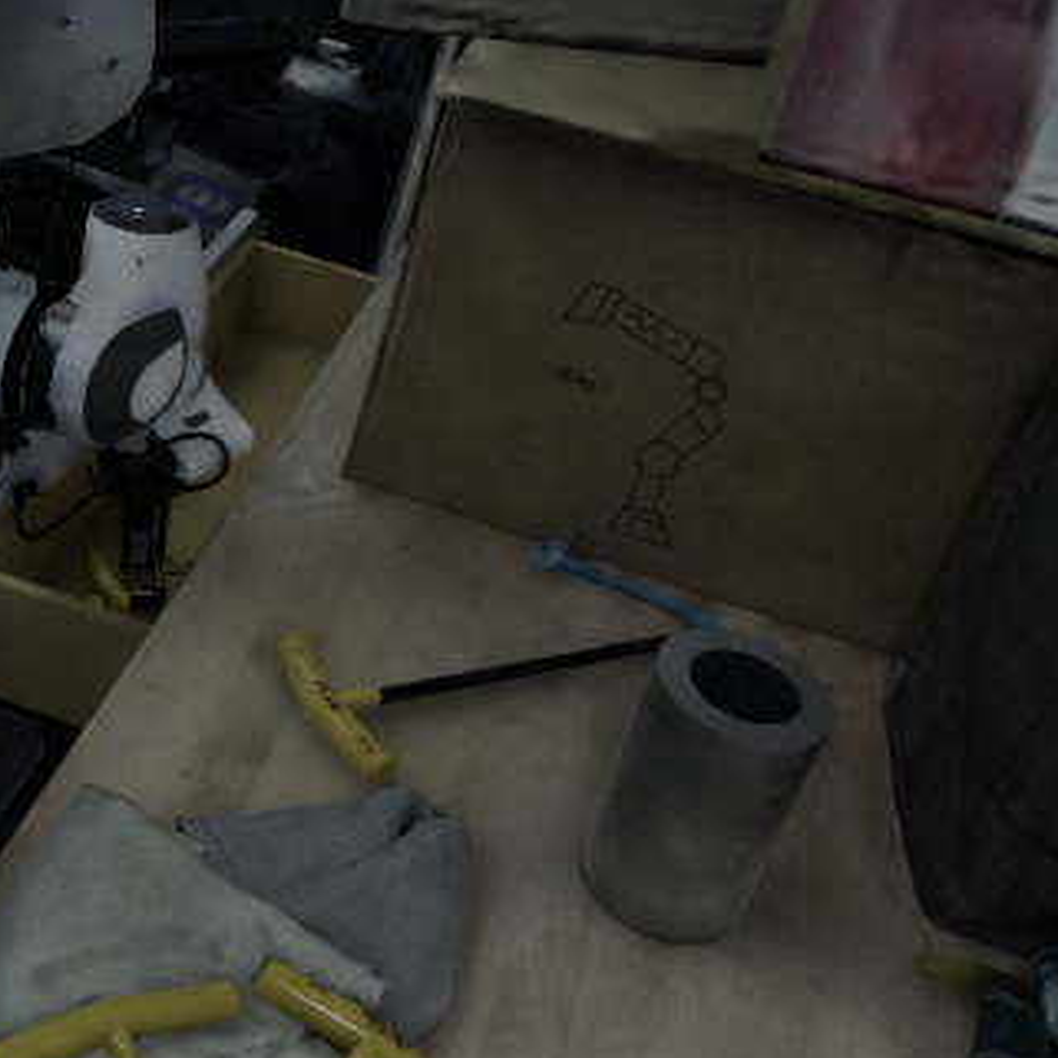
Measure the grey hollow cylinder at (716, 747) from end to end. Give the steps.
True size ≈ 18.1 cm
Edge pixels: (628, 928), (767, 644)
Size in pixels = sqrt((767 - 628)^2 + (928 - 644)^2) = 316 px
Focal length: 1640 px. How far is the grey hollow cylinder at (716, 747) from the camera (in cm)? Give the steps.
Distance = focal length * true size / size in pixels = 1640 * 18.1 / 316 = 93.9 cm
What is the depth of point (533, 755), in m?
1.054
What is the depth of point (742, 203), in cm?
108.4
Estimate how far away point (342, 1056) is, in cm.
80.9
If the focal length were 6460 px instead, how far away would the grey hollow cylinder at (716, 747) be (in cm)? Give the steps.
Distance = focal length * true size / size in pixels = 6460 * 18.1 / 316 = 370.0 cm
